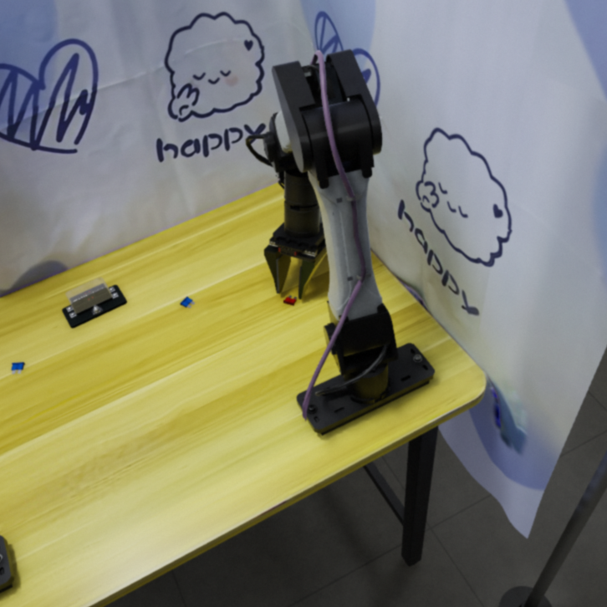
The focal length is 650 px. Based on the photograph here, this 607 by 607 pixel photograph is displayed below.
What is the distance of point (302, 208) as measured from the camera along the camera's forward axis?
1.016 meters

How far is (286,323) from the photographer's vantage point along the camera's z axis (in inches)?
41.88

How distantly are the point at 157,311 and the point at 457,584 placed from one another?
942 millimetres

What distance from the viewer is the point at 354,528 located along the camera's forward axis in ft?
5.163

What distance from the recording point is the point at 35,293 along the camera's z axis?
1.167 meters

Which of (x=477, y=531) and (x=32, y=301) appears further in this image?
(x=477, y=531)

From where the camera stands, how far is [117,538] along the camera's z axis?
2.745 feet

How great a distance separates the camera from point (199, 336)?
1062mm

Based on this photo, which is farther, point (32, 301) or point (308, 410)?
point (32, 301)

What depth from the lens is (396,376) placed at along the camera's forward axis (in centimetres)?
94.2

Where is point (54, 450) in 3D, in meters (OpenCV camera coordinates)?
(-0.359, 0.212, 0.939)

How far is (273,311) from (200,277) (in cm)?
16.2

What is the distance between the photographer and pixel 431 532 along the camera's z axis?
1.549 m

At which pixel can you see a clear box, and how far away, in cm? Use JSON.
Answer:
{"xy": [77, 299], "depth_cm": 109.3}

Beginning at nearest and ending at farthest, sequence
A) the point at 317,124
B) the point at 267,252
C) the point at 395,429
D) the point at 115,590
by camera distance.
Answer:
the point at 317,124, the point at 115,590, the point at 395,429, the point at 267,252

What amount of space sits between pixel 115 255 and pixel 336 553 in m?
0.872

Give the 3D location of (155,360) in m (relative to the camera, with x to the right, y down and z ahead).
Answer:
(-0.234, 0.091, 1.036)

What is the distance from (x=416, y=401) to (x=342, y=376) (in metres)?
0.114
